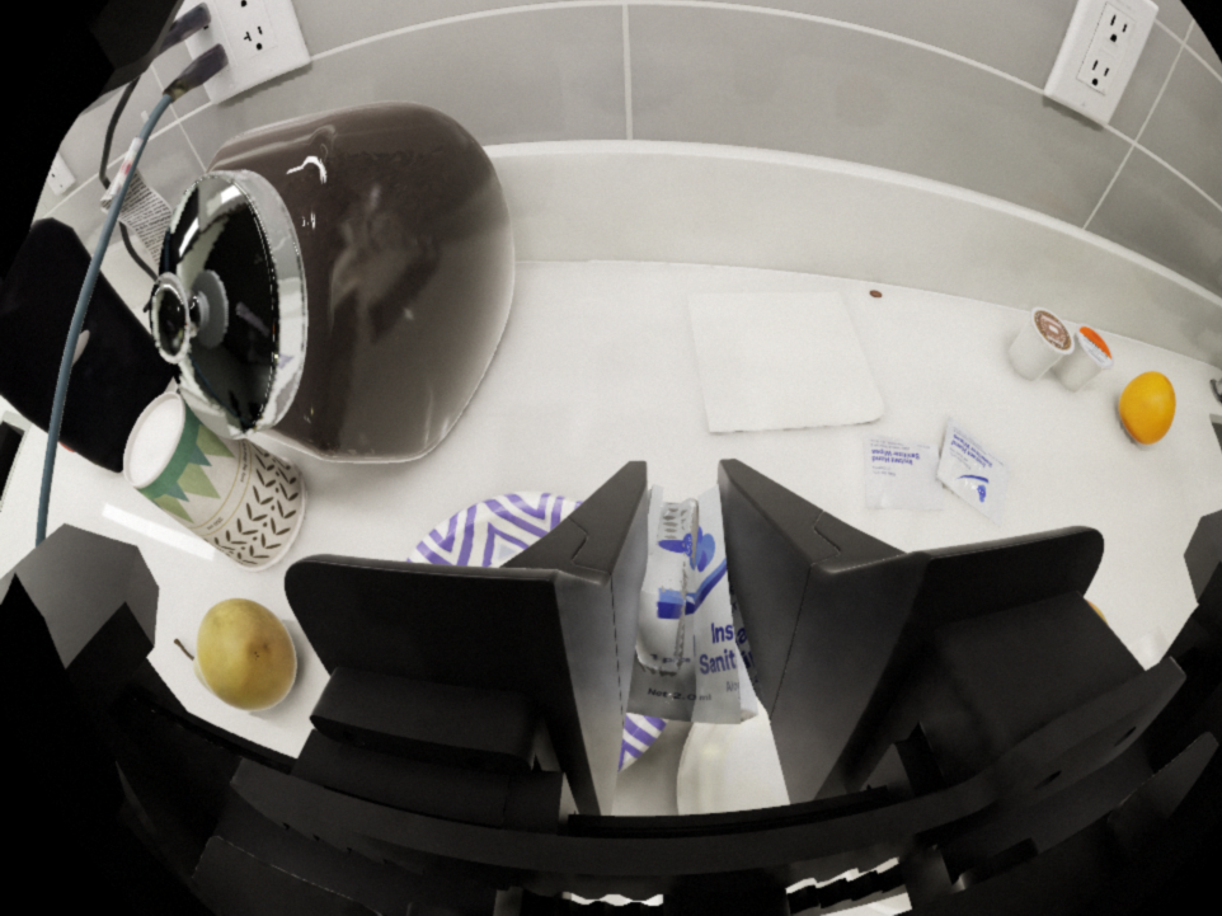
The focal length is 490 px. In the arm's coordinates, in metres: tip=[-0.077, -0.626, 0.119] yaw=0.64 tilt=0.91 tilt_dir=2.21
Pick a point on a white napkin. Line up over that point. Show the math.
White napkin: at (751, 355)
Where the gripper would land: (662, 584)
Offset right in the image ≈ 0.067 m
Offset up in the image ≈ 0.159 m
Image right, in the arm's axes = (cos(yaw), sin(yaw)) = (cos(0.64), sin(0.64)) = (0.802, 0.597)
Image up, in the arm's axes = (-sin(yaw), cos(yaw)) = (-0.597, 0.802)
Move = offset right × image right + offset up × image up = 0.067 × (0.802, 0.597) + 0.159 × (-0.597, 0.802) = (-0.041, 0.168) m
New position = tip + move = (-0.077, -0.626) + (-0.041, 0.168) = (-0.118, -0.458) m
Length of the move = √((-0.041)² + 0.168²) = 0.173 m
Lined up before the move (within 0.02 m)? 0.173 ≥ 0.02, so no
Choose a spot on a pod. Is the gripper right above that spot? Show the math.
Pod: at (1037, 353)
Where the gripper would land: (662, 584)
Offset right in the image ≈ 0.305 m
Offset up in the image ≈ 0.148 m
Image right, in the arm's axes = (cos(yaw), sin(yaw)) = (cos(0.64), sin(0.64)) = (0.802, 0.597)
Image up, in the arm's axes = (-sin(yaw), cos(yaw)) = (-0.597, 0.802)
Move = offset right × image right + offset up × image up = 0.305 × (0.802, 0.597) + 0.148 × (-0.597, 0.802) = (0.156, 0.301) m
New position = tip + move = (-0.077, -0.626) + (0.156, 0.301) = (0.079, -0.325) m
Length of the move = √(0.156² + 0.301²) = 0.339 m
Lined up (within 0.02 m)? 0.339 ≥ 0.02, so no
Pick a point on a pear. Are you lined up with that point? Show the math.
Pear: at (239, 667)
Where the gripper would land: (662, 584)
Offset right in the image ≈ -0.220 m
Offset up in the image ≈ -0.067 m
Image right, in the arm's axes = (cos(yaw), sin(yaw)) = (cos(0.64), sin(0.64)) = (0.802, 0.597)
Image up, in the arm's axes = (-sin(yaw), cos(yaw)) = (-0.597, 0.802)
Move = offset right × image right + offset up × image up = -0.220 × (0.802, 0.597) + (-0.067) × (-0.597, 0.802) = (-0.136, -0.185) m
New position = tip + move = (-0.077, -0.626) + (-0.136, -0.185) = (-0.213, -0.811) m
Length of the move = √((-0.136)² + (-0.185)²) = 0.230 m
Lined up (within 0.02 m)? 0.230 ≥ 0.02, so no
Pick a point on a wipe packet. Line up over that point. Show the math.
Wipe packet: at (911, 469)
Where the gripper would land: (662, 584)
Offset right in the image ≈ 0.166 m
Offset up in the image ≈ 0.069 m
Image right, in the arm's axes = (cos(yaw), sin(yaw)) = (cos(0.64), sin(0.64)) = (0.802, 0.597)
Image up, in the arm's axes = (-sin(yaw), cos(yaw)) = (-0.597, 0.802)
Move = offset right × image right + offset up × image up = 0.166 × (0.802, 0.597) + 0.069 × (-0.597, 0.802) = (0.092, 0.154) m
New position = tip + move = (-0.077, -0.626) + (0.092, 0.154) = (0.015, -0.472) m
Length of the move = √(0.092² + 0.154²) = 0.179 m
Lined up before the move (within 0.02 m)? 0.179 ≥ 0.02, so no
